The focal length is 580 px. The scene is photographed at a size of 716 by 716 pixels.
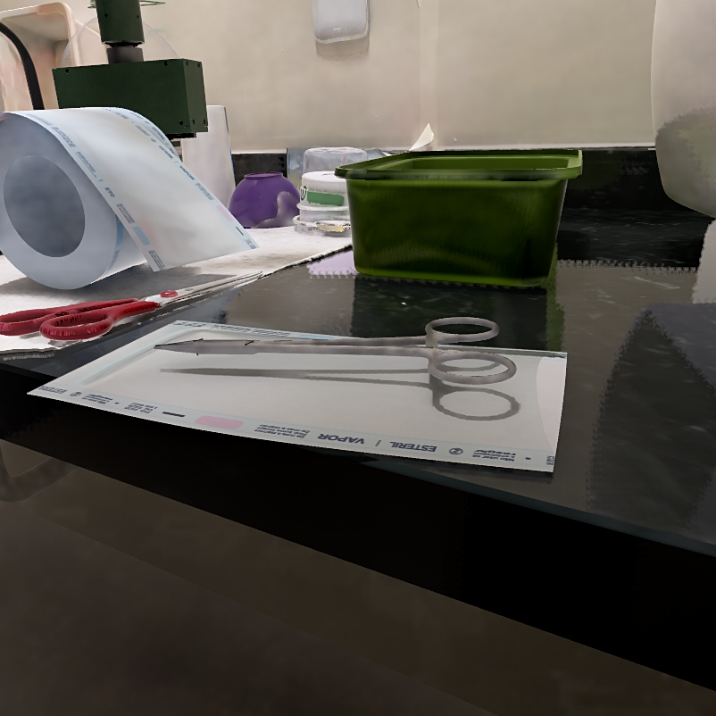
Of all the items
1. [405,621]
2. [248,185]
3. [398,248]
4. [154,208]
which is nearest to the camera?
[398,248]

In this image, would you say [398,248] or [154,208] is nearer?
[398,248]

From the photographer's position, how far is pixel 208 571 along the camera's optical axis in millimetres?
1253

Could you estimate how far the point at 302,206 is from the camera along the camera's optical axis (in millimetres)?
663

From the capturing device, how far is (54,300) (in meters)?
0.422

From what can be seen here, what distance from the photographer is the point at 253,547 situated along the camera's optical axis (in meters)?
1.158

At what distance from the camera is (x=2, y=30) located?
29.25 inches

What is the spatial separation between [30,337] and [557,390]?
0.303 meters

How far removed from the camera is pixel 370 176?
1.148 feet

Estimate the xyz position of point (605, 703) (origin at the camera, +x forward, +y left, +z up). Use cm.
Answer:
(91.7, -37.0, -51.8)

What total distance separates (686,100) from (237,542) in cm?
107.8

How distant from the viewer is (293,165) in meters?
0.797

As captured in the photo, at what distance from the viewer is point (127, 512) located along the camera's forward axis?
4.314ft

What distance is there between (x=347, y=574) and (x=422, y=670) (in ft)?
0.698

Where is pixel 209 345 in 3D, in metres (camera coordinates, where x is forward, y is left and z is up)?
(0.234, 0.061, 0.005)

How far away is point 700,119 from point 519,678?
922 millimetres

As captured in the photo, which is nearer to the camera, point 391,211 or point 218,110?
point 391,211
